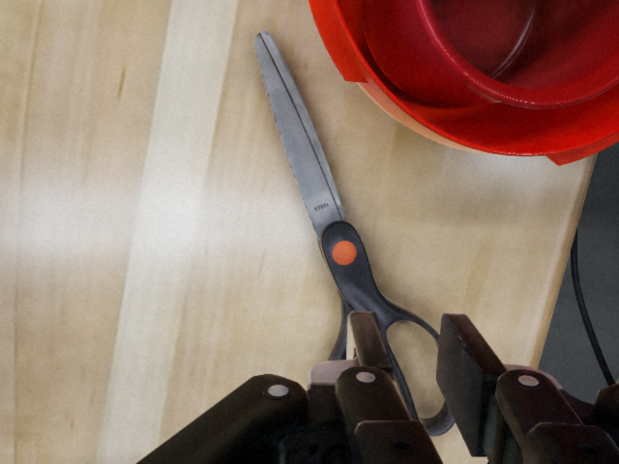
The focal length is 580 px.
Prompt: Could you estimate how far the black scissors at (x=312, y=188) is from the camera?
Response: 25.1 cm

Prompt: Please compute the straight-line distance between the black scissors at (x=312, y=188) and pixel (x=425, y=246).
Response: 6.3 cm

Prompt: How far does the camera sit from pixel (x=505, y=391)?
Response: 11.8 cm

